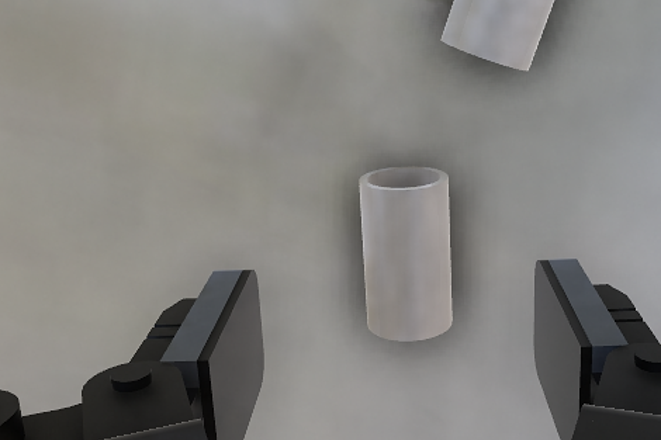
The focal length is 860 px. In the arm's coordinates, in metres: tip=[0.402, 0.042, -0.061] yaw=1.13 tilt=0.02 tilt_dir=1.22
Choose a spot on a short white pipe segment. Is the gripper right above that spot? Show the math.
Short white pipe segment: at (394, 280)
Spot straight below the gripper: (395, 261)
Error right in the picture ≈ -0.001 m
Error up in the picture ≈ -0.005 m
Picture right, in the arm's axes = (cos(yaw), sin(yaw)) = (cos(1.13), sin(1.13)) = (0.427, 0.904)
Picture up, in the arm's axes = (-sin(yaw), cos(yaw)) = (-0.904, 0.427)
Move = error right * picture right + error up * picture up = -0.001 * (0.427, 0.904) + (-0.005) * (-0.904, 0.427) = (0.004, -0.003) m
Goal = tip + move = (0.402, 0.042) + (0.004, -0.003) = (0.406, 0.039) m
Length of the move = sqrt(0.004^2 + (-0.003)^2) = 0.005 m
Lined up (within 0.02 m)? 0.005 < 0.02, so yes
